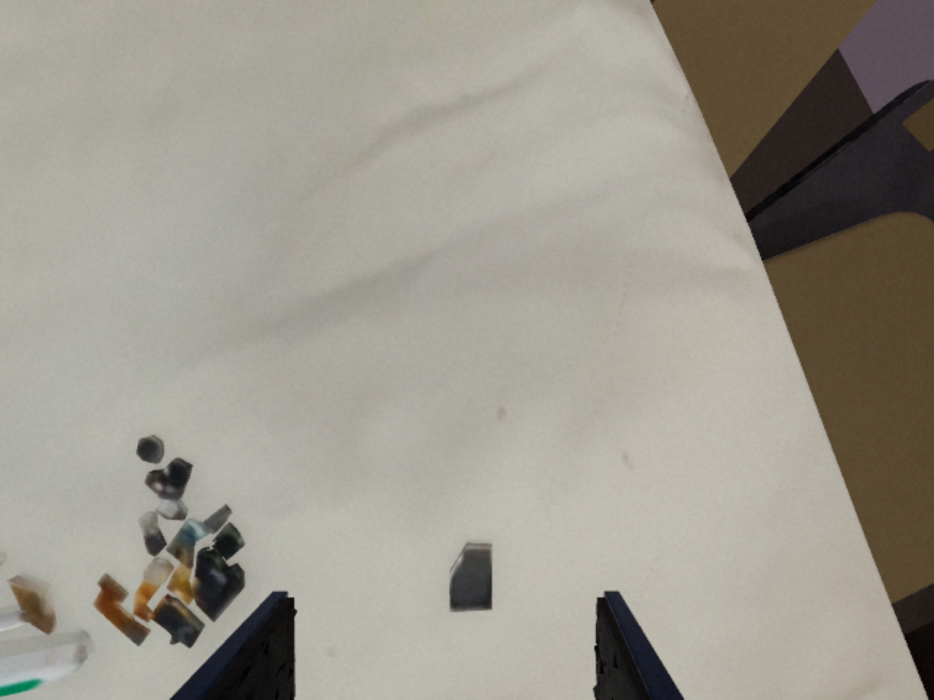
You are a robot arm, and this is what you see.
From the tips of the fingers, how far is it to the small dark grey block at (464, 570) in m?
0.069 m
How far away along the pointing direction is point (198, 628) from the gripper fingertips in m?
0.068 m
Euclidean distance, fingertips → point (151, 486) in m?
0.135 m
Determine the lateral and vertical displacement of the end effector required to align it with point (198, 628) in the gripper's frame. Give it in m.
0.099 m left / 0.035 m down
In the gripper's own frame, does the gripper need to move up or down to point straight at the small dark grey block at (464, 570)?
down
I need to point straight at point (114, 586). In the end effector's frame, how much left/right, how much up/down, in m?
0.132 m left / 0.020 m down
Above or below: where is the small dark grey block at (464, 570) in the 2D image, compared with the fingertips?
above
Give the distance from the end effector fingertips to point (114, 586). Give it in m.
0.150 m
